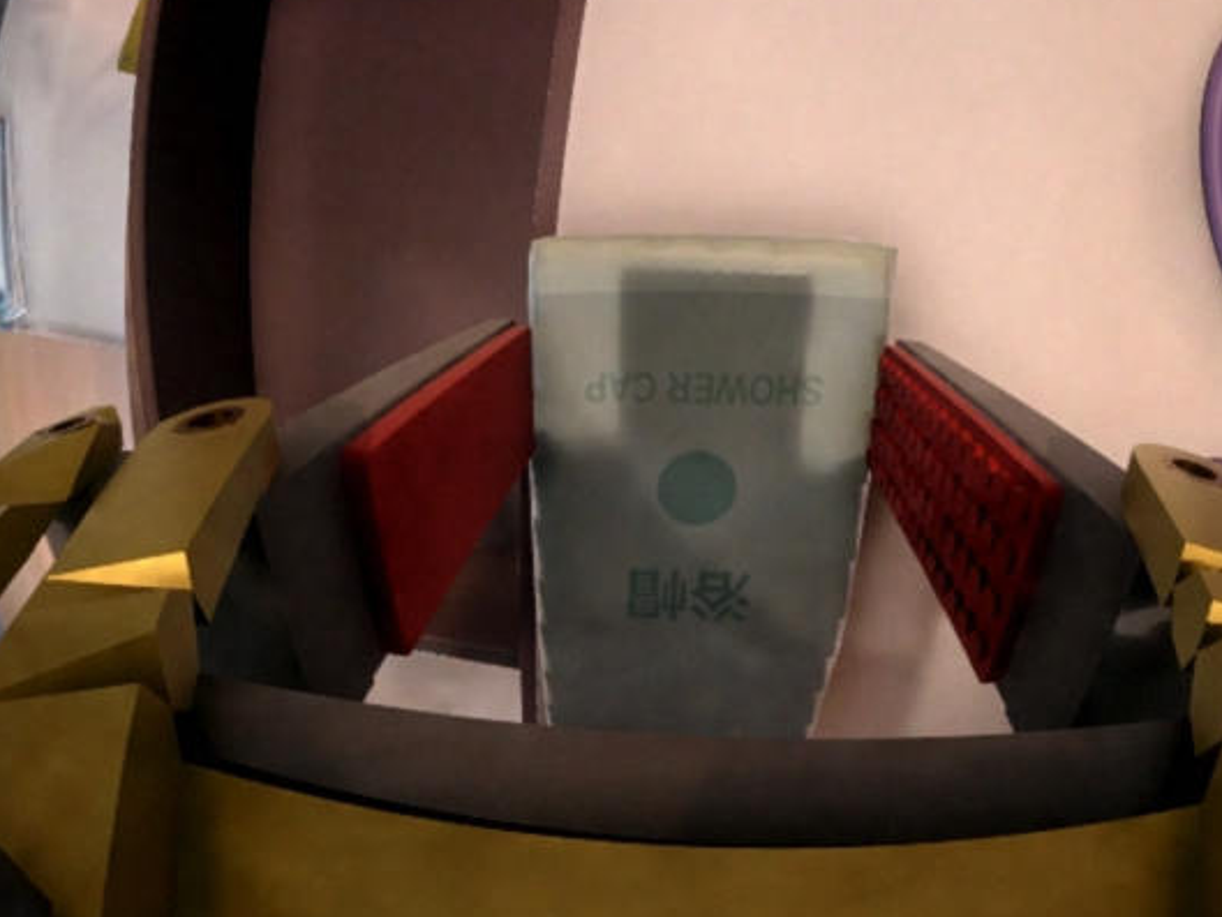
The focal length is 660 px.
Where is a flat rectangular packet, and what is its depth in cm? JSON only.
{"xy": [744, 557], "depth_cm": 11.6}
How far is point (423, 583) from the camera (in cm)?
6.3
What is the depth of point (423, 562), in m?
0.063
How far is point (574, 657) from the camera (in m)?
0.127
